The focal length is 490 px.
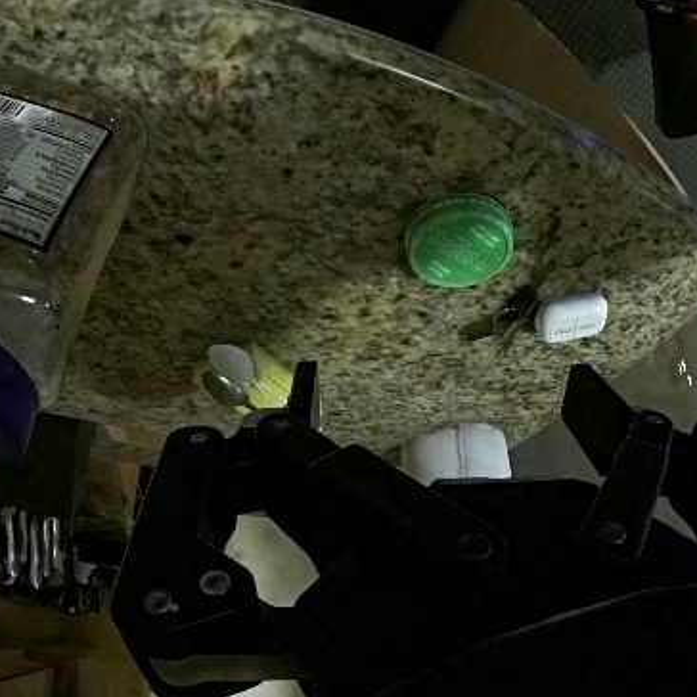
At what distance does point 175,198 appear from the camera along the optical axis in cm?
27.8

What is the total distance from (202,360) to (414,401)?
218mm

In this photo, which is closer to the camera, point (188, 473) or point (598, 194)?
point (188, 473)

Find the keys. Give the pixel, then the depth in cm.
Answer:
(525,295), 34.7 cm

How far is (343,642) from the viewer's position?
2.41 inches

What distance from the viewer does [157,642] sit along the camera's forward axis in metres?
0.06

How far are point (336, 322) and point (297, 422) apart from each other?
27.7 cm

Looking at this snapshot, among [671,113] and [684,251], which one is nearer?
[684,251]

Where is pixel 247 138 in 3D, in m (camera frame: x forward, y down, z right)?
(0.247, -0.115, -0.055)

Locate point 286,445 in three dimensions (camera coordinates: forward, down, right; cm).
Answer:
(10.4, 2.1, -1.4)

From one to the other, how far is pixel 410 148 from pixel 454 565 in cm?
23.7

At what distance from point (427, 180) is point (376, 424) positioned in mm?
327

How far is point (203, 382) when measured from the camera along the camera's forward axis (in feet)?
1.37

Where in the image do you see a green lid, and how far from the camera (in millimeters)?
(470,234), 288 millimeters

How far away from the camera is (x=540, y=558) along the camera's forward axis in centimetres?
7.5

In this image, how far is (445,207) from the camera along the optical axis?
0.913 ft

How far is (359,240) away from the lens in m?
0.31

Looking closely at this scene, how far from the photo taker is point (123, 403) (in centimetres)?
49.8
